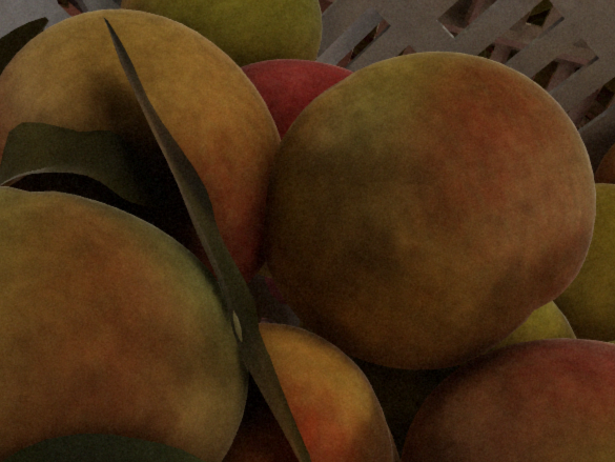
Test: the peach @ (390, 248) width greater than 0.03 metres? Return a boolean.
true

